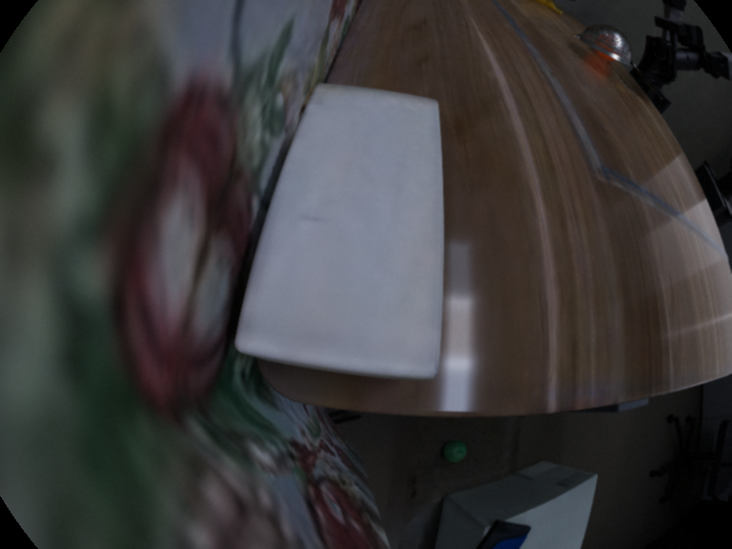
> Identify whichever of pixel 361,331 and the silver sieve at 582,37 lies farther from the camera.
The silver sieve at 582,37.
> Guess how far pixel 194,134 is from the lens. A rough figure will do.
7 cm.
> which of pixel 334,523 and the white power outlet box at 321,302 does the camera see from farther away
Pixel 334,523.
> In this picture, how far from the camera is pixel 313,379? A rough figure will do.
13 cm.
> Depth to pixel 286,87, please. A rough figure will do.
14 cm.
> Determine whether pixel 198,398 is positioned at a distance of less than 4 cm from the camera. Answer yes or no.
No.
